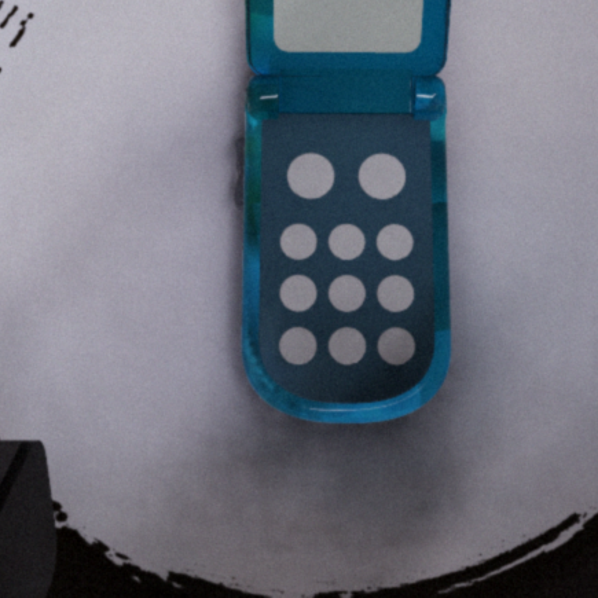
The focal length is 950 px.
**Question:** how far in front of the tool tip is pixel (364, 470), along the approach
[A] 5.4cm [B] 9.4cm [C] 16.5cm [D] 28.8cm
**Answer:** [B] 9.4cm

**Question:** how far in front of the tool tip is pixel (149, 572), along the approach
[A] 7.6cm [B] 11.6cm
**Answer:** [A] 7.6cm

**Question:** If you want to line up with pixel (149, 572), is it a left or a right move?
[A] right [B] left
**Answer:** [B] left

